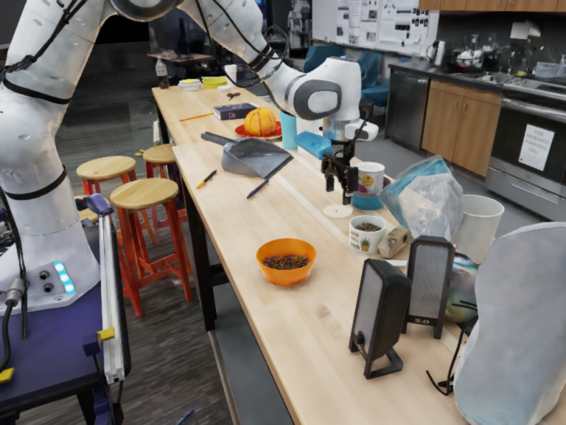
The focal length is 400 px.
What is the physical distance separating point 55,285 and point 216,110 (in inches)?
55.69

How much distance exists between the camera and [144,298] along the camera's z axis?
2284mm

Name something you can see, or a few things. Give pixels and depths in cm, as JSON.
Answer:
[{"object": "black speaker", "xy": [383, 287], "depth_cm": 52.0}, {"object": "orange bowl", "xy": [293, 243], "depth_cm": 85.7}, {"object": "clear lid", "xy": [327, 211], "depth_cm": 106.8}, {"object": "stool", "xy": [142, 195], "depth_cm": 200.3}]

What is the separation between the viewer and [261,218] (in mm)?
1047

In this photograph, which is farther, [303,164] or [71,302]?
[303,164]

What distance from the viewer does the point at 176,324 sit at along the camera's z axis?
2091 mm

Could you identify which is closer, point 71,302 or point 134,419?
point 71,302

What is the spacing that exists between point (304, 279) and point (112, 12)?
588 millimetres

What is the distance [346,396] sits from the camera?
56.2 cm

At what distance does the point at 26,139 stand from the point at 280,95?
0.516m

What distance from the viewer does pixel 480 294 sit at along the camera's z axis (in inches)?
17.15

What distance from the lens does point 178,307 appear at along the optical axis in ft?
7.242

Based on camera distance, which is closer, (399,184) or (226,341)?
(399,184)

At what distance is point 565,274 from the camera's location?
43.6cm

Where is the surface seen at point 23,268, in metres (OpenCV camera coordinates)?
(-0.494, 0.106, 0.766)

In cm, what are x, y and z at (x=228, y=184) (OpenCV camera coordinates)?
(-17.0, -8.9, 126.4)

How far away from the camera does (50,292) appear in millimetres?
802

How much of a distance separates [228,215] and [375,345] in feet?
2.002
